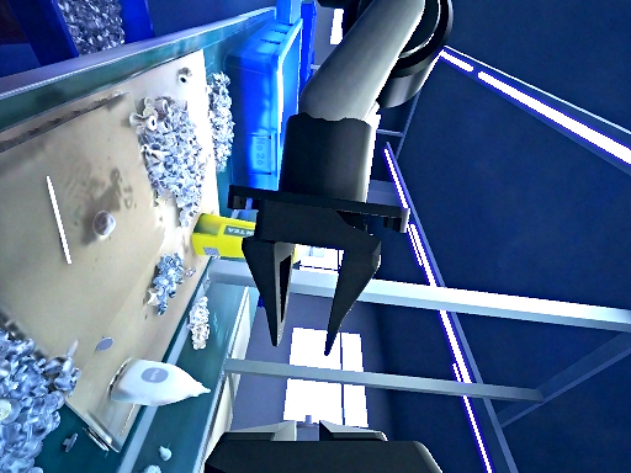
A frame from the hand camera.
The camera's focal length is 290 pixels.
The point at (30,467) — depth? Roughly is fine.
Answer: Close to 20cm.
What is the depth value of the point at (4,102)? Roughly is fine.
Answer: About 17cm.
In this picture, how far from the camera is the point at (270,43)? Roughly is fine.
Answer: I'd say 69cm.
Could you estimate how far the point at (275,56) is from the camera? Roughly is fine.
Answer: I'd say 55cm.
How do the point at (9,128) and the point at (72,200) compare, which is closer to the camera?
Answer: The point at (9,128).
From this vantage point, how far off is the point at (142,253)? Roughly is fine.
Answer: Estimated at 32cm.
